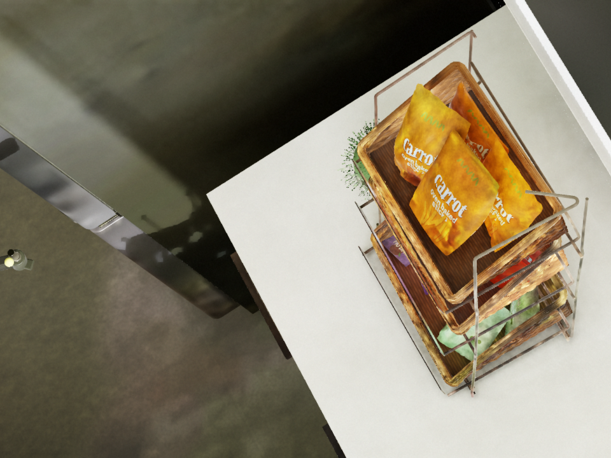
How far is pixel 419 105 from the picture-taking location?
356.7cm

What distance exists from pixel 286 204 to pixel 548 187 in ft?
2.273

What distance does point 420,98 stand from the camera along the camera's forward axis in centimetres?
356.5

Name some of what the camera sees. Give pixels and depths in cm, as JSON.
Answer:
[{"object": "tiered basket rack", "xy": [478, 315], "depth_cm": 359.9}, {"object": "orange chip bag", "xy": [433, 127], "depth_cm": 356.2}, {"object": "orange chip bags", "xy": [441, 212], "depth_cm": 359.0}]

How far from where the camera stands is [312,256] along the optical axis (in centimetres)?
404.6

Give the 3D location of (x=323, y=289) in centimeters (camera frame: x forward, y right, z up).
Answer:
(402.2, 3.0, -10.0)

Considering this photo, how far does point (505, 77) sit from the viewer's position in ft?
13.217

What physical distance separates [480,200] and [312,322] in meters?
0.579

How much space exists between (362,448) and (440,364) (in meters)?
0.190

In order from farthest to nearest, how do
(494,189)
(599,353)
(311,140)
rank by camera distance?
(311,140) → (599,353) → (494,189)

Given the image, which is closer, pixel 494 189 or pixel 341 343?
pixel 494 189

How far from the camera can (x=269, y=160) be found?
412.1cm

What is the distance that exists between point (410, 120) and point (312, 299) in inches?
21.42

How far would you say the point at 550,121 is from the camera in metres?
3.981

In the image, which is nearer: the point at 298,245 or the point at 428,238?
the point at 428,238

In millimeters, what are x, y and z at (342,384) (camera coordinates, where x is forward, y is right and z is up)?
(3965, 59, -253)

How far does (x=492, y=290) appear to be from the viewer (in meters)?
3.752

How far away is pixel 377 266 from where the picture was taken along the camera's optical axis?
4004 mm
